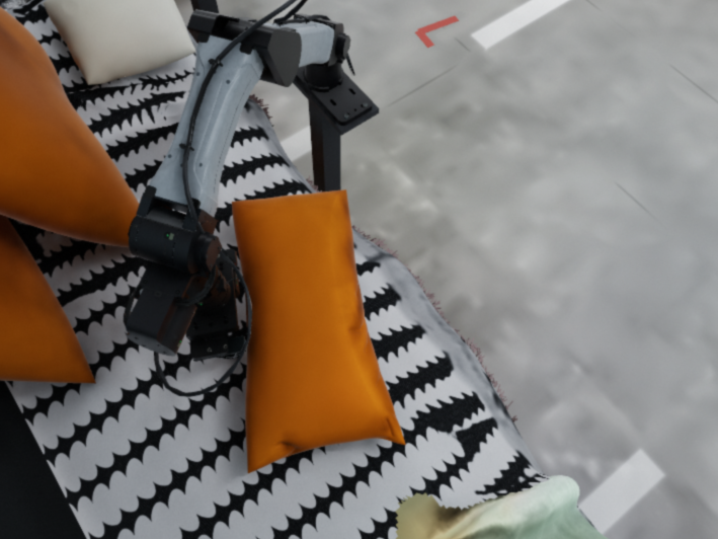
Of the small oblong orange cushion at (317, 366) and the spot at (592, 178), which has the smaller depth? The small oblong orange cushion at (317, 366).
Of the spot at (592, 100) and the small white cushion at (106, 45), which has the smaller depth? The small white cushion at (106, 45).
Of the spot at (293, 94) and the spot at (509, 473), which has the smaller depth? The spot at (509, 473).
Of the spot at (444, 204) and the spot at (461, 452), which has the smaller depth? The spot at (461, 452).
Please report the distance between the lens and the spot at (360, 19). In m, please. 1.74 m.
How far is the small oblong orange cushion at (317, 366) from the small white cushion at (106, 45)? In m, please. 0.67 m.
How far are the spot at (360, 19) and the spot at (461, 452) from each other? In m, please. 1.29 m.
